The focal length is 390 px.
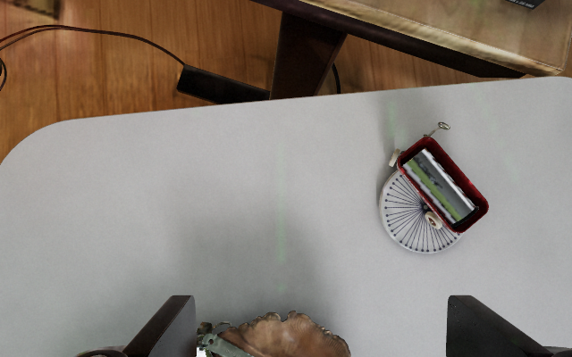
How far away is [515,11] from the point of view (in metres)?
0.483

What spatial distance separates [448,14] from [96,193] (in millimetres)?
456

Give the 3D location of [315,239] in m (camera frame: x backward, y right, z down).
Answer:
(-0.436, 0.032, 0.068)

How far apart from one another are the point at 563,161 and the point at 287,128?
13.10 inches

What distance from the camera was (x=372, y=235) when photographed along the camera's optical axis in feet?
1.449

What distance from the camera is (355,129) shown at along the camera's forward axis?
45.7 cm

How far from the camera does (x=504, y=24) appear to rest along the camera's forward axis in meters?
0.480

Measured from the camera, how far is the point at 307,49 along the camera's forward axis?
2.157ft

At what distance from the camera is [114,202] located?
1.397 ft

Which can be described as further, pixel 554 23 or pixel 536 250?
pixel 554 23

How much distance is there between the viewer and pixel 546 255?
45.3cm

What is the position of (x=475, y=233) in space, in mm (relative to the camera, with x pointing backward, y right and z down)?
(-451, 217, 63)

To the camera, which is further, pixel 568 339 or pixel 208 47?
pixel 208 47

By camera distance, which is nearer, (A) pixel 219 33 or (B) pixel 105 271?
(B) pixel 105 271

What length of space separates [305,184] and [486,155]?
219mm

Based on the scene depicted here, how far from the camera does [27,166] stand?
0.424m

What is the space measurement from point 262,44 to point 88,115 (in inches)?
22.40
